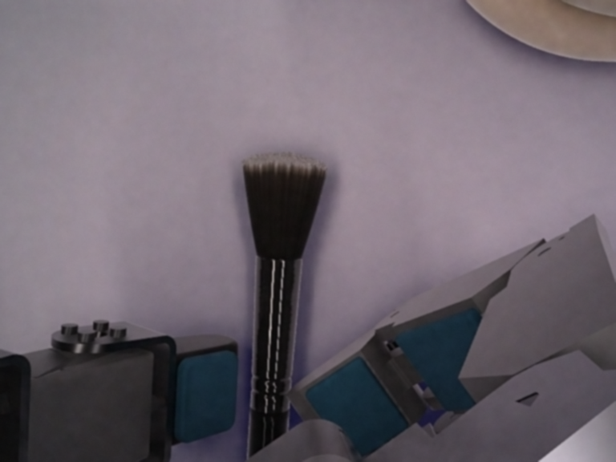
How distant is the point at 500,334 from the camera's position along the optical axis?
0.085 m

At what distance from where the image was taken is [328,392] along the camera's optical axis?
0.514 feet

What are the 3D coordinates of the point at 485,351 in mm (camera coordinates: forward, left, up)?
(83, -24, -17)

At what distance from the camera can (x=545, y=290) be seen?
0.298 ft

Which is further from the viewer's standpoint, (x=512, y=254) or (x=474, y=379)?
(x=512, y=254)

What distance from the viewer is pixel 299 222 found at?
169 mm

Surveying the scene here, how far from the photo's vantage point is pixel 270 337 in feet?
0.564

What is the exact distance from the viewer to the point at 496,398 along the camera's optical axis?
0.066 meters

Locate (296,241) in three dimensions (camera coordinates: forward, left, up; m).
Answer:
(0.171, 0.003, -0.003)

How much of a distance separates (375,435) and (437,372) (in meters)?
0.028

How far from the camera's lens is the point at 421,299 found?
0.158 metres

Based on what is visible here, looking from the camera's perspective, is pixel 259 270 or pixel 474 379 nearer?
pixel 474 379

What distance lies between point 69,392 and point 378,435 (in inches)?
2.99

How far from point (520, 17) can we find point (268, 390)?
12.0 centimetres

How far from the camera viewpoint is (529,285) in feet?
0.328

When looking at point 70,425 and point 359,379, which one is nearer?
point 70,425

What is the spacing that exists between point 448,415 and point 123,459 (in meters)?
0.085

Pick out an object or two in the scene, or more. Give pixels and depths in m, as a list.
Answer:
- black makeup brush [281,222]: 0.168 m
